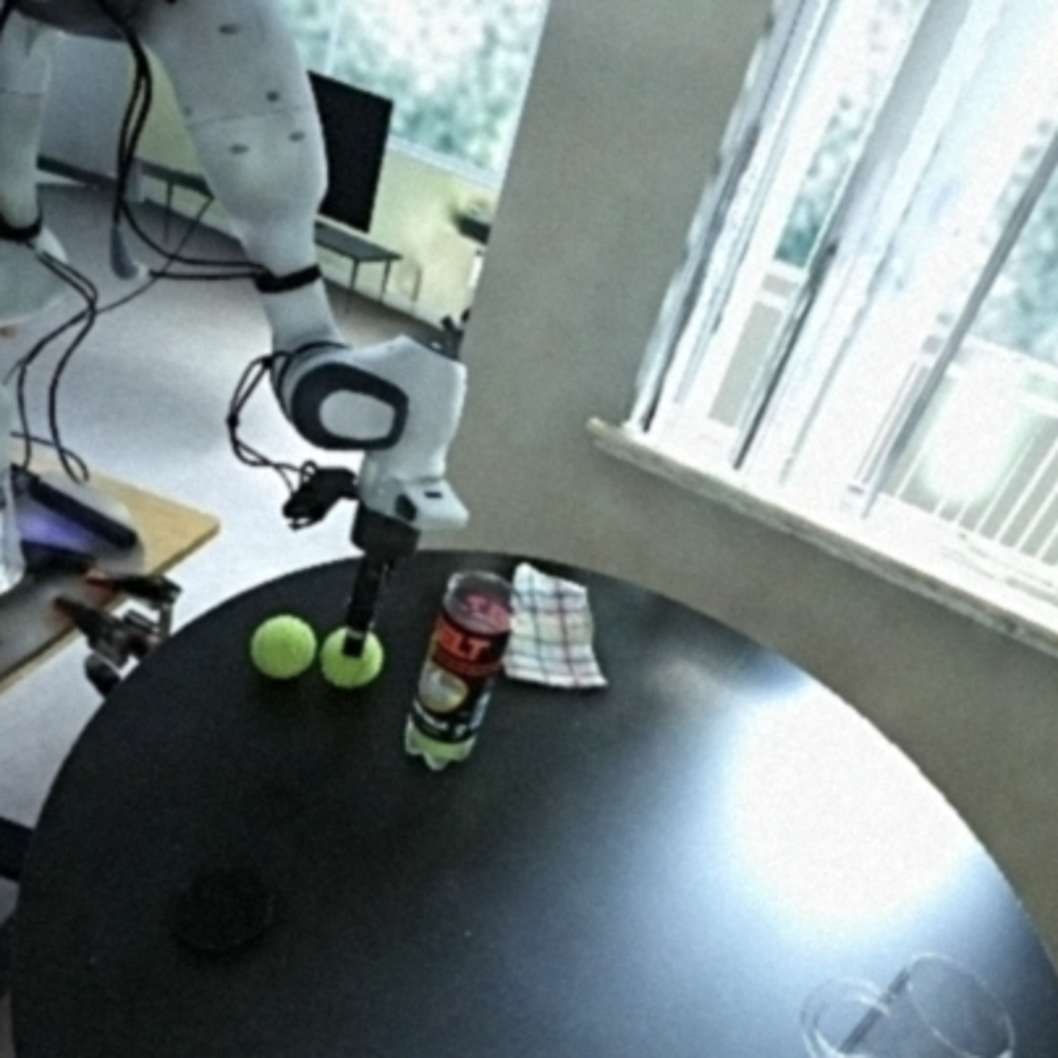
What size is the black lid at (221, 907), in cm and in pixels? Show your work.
Physical span ≈ 7.7 cm
Endpoints: (221, 864), (221, 955)
Span in pixels = 955 - 864 = 91 px
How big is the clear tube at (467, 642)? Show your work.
Physical span ≈ 20.9 cm
Endpoints: (426, 759), (492, 573)
Span in pixels = sqrt((492 - 426)^2 + (759 - 573)^2) = 197 px
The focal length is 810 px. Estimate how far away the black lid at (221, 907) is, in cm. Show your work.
Depth = focal length * physical span / span in pixels = 810 * 7.7 / 91 = 68.5 cm
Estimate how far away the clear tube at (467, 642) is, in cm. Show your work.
Depth = focal length * physical span / span in pixels = 810 * 20.9 / 197 = 85.9 cm
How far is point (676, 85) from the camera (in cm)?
137.1
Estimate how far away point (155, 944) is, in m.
0.631
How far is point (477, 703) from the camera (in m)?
0.832
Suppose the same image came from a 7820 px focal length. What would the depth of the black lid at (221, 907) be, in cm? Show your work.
Depth = focal length * physical span / span in pixels = 7820 * 7.7 / 91 = 661.7 cm
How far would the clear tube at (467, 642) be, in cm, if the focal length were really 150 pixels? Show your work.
Depth = focal length * physical span / span in pixels = 150 * 20.9 / 197 = 15.9 cm
